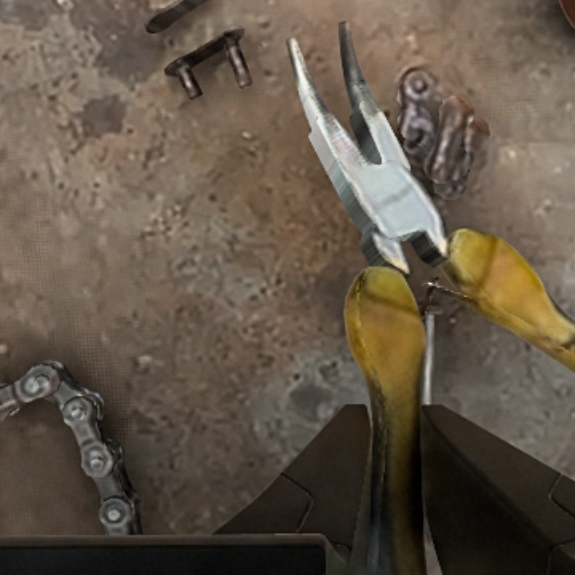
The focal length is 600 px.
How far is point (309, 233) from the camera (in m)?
0.151
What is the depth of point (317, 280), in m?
0.151
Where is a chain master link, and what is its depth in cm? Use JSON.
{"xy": [186, 79], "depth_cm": 14.2}
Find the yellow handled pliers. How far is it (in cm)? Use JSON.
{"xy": [403, 208], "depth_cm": 11.1}
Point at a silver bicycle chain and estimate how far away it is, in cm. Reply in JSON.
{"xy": [87, 422], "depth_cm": 14.6}
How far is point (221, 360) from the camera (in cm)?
15.2
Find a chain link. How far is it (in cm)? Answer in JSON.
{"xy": [460, 107], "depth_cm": 14.2}
